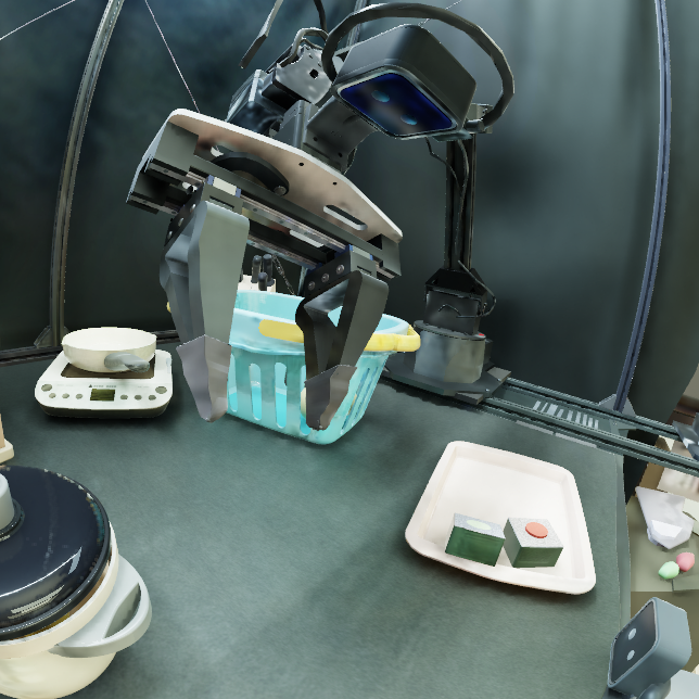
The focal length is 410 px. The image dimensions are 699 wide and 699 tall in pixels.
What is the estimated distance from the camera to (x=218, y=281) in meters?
0.14

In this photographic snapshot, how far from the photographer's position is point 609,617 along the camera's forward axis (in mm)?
195

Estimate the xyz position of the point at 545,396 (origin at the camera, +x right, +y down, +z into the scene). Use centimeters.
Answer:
(37.1, 8.8, 71.6)

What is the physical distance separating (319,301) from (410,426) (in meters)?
0.32

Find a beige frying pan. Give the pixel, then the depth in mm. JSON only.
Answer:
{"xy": [106, 342], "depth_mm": 484}

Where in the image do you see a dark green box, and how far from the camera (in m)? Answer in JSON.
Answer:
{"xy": [542, 545], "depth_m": 0.246}

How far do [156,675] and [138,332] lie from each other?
438mm

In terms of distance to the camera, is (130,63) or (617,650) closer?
(617,650)

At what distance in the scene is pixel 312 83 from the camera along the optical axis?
20.9 cm

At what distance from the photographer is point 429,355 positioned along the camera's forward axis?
634mm

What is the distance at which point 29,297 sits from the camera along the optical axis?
1.581 ft

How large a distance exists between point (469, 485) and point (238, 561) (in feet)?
0.75

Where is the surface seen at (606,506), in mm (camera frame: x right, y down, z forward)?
(263, 161, 344)

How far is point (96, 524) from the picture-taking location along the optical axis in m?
0.15

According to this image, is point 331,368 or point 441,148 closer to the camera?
point 331,368

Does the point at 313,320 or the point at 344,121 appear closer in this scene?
the point at 344,121

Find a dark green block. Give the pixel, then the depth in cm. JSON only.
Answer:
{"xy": [459, 542], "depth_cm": 24.3}

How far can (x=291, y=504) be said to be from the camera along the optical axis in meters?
0.30

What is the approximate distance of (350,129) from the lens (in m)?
0.18

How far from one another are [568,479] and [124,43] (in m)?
0.87
